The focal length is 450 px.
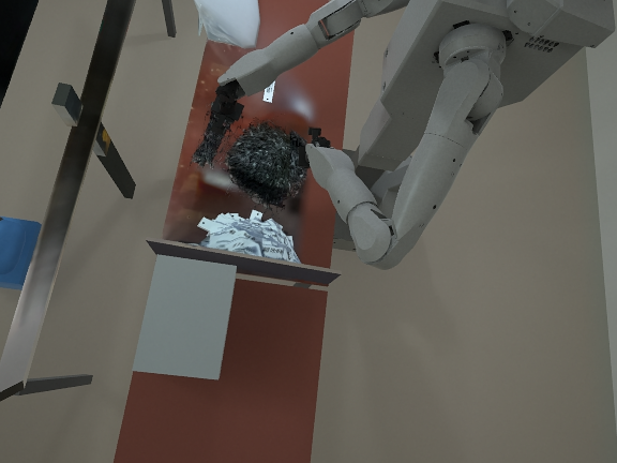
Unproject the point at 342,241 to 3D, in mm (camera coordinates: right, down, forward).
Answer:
(171, 51, 2293)

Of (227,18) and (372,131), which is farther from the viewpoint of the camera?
(227,18)

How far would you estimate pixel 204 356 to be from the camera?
1.274 m

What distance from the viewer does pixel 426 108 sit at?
1.376 metres

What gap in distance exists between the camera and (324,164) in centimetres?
130.9

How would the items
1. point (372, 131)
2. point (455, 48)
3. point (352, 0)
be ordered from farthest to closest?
point (372, 131)
point (352, 0)
point (455, 48)

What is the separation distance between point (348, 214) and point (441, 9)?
52.8cm

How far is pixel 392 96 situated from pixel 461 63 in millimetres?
312

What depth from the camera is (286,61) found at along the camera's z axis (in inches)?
56.99

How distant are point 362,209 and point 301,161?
445mm

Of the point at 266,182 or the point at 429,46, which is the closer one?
the point at 429,46

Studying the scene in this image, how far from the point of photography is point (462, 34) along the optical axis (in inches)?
41.06

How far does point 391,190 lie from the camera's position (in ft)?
6.944

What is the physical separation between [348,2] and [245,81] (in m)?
0.407

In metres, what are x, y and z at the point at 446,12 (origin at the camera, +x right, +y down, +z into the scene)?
(0.309, -0.492, 1.013)

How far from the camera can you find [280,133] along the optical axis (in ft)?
5.739

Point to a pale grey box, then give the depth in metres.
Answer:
(186, 297), 1.309 metres

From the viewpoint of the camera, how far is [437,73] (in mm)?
1214
